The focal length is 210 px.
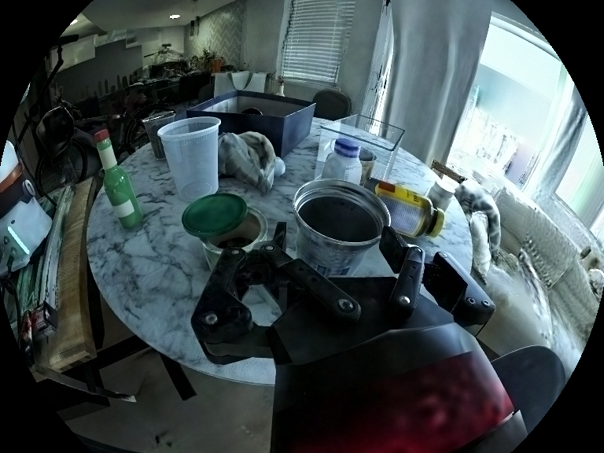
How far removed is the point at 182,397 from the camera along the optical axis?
19.94 inches

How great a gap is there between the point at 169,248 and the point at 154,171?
0.298 meters

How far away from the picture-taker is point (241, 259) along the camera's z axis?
0.106m

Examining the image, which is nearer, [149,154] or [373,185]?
[373,185]

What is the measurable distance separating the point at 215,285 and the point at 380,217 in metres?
0.174

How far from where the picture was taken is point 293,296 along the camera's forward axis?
0.102 m

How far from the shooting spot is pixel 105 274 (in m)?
0.220

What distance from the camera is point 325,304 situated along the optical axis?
0.075 meters

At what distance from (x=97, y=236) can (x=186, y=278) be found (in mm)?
235

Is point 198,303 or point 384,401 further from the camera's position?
point 198,303

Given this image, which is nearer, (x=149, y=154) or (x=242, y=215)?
(x=242, y=215)

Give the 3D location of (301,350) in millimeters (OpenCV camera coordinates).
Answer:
(0, 40, 61)

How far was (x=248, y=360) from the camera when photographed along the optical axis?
0.187m

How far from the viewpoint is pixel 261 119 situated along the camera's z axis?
450 mm

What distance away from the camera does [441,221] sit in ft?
1.014

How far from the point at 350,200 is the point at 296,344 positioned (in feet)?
0.641

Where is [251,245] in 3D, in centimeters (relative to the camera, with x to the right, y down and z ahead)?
(-5.5, 2.1, 22.6)
